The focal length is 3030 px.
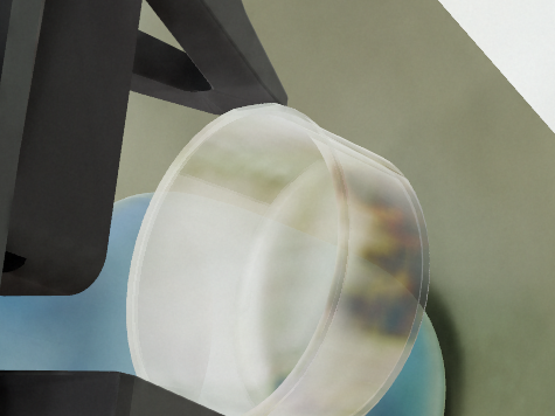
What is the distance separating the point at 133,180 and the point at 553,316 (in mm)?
213

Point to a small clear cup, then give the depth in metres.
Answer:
(224,298), 0.531 metres

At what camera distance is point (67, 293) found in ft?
1.40

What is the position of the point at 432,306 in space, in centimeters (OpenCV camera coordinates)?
(4.6, 2.9, 89.6)

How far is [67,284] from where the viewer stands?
0.42 metres

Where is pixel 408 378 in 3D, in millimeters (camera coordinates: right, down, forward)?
(37, 48, 856)

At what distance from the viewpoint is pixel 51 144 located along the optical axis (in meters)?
0.42

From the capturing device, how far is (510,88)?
891 millimetres

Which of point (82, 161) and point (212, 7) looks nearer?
point (82, 161)

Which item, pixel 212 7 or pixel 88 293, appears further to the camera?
pixel 88 293

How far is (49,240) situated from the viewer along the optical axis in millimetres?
416

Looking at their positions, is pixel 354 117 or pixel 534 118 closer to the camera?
pixel 534 118

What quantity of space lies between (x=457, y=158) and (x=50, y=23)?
1.598 feet

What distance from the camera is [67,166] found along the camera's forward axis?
42.1 centimetres

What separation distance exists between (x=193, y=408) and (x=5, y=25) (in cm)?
7.4

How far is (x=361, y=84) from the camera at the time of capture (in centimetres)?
94.4

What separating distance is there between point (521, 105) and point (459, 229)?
0.04 metres

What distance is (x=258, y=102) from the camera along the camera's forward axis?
0.50 metres
